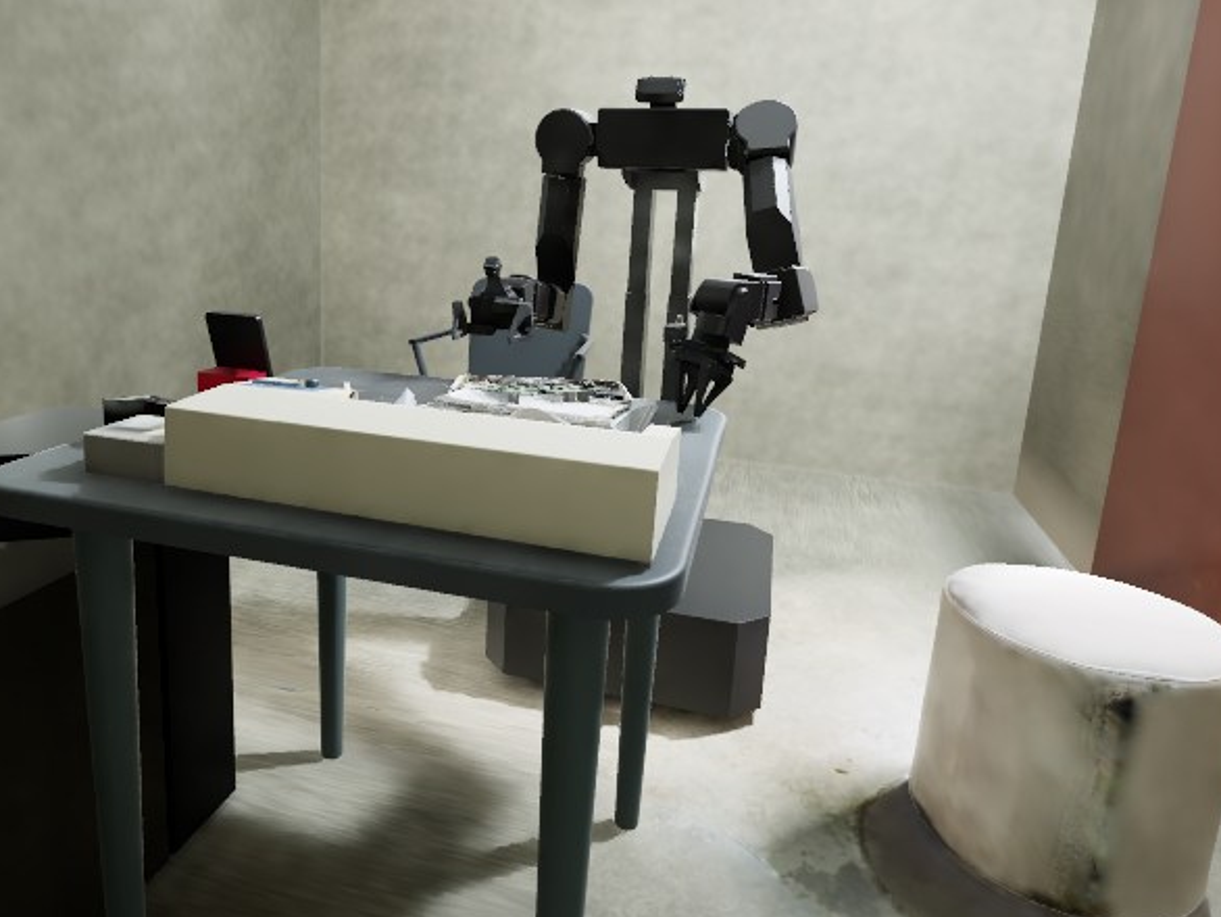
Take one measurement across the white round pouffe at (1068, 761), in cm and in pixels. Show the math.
Actual size ≈ 54.2 cm
Edge pixels: (1039, 904), (1107, 579)
Size in pixels = √((1107 − 1039)² + (904 − 579)²) = 332 px
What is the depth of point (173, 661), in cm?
135.6
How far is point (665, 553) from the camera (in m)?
0.81
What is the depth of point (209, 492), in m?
0.93
